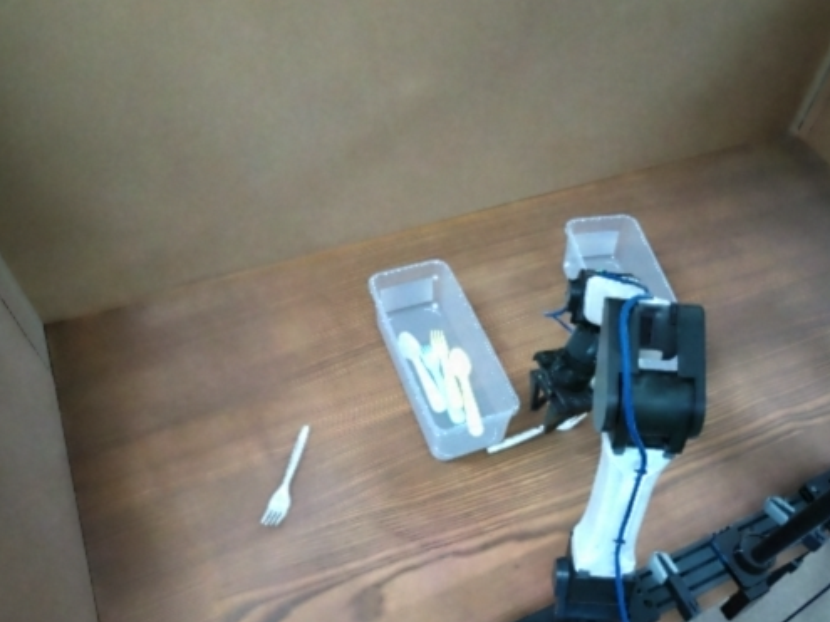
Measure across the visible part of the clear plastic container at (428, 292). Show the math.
Physical size ≈ 14.8 cm
Edges: (398, 375), (485, 337)
Size in pixels = √((485 - 398)² + (375 - 337)²) = 95 px
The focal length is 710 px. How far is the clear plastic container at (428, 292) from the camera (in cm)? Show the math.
Depth = focal length · physical size / size in pixels = 710 · 14.8 / 95 = 110.6 cm
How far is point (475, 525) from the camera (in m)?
0.990
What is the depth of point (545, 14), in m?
1.137
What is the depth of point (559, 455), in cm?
107.3
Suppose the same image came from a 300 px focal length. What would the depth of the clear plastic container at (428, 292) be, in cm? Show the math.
Depth = focal length · physical size / size in pixels = 300 · 14.8 / 95 = 46.7 cm
